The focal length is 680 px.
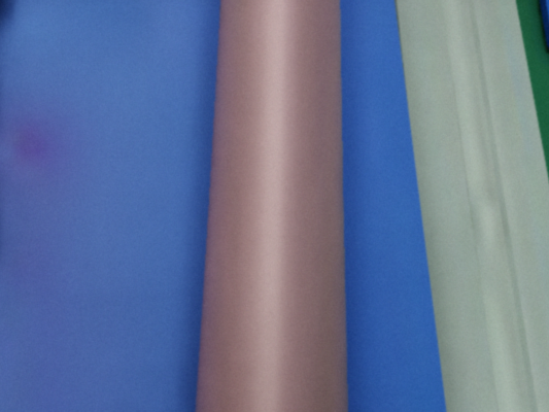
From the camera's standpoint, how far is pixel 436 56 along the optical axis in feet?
0.62

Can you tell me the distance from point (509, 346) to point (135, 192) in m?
0.10

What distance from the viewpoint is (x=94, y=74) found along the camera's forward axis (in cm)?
15.0

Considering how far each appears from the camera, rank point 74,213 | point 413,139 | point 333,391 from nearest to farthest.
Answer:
point 333,391, point 74,213, point 413,139

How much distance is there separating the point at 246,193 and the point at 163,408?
43 mm

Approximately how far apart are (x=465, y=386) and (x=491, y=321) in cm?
1.8

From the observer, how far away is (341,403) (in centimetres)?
11.8

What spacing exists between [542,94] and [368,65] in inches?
2.56

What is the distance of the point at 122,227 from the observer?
0.452 ft

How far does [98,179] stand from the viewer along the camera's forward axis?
0.14 metres

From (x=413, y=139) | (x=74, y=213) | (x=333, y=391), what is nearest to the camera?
(x=333, y=391)

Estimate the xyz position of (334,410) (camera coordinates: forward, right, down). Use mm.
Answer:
(115, 10, 35)

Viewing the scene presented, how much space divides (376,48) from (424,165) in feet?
0.11

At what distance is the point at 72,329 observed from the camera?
0.13 metres

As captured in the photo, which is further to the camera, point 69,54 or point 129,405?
point 69,54

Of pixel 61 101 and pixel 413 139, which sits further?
pixel 413 139

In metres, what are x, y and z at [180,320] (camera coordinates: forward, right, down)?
(0.133, -0.018, 0.022)

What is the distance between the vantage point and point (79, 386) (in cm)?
12.5

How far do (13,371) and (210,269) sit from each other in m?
0.04

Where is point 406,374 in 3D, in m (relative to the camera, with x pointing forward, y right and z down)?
(0.137, 0.027, 0.034)

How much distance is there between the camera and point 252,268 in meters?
0.12

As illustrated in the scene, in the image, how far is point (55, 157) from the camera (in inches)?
5.54
